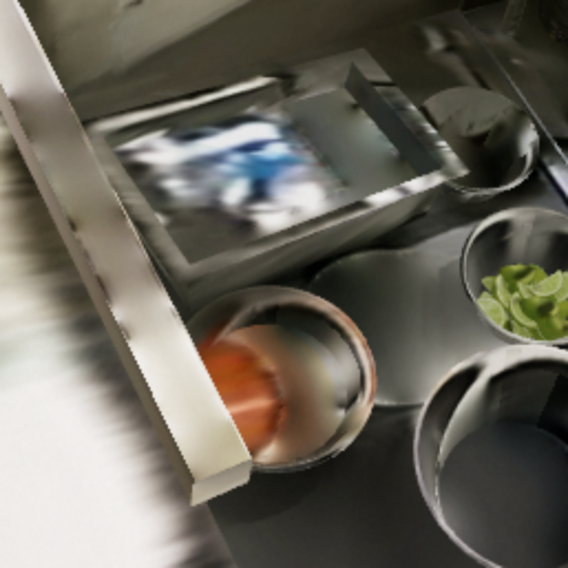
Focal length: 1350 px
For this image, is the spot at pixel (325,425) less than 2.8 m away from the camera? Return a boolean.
true
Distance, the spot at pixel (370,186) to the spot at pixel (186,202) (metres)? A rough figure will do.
about 0.2 m
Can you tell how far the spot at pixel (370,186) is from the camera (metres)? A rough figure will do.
about 1.7 m
